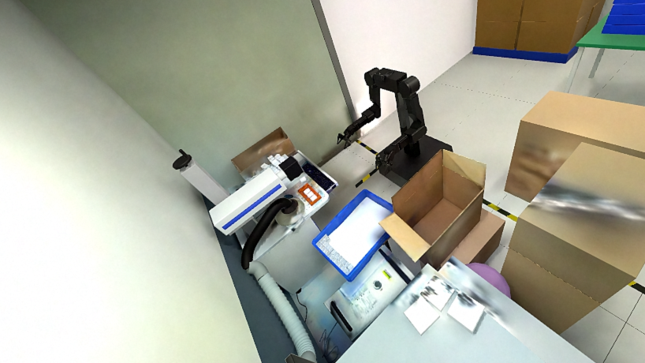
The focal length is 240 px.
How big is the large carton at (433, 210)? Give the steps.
True size ≈ 68.7 cm
Edges: (401, 247), (478, 161)
Size in the image = sqrt((478 - 401)^2 + (247 - 161)^2) = 115 px
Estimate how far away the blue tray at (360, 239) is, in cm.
182.7
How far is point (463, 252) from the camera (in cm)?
158.7
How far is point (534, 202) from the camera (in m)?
1.053
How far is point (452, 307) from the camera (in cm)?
107.6
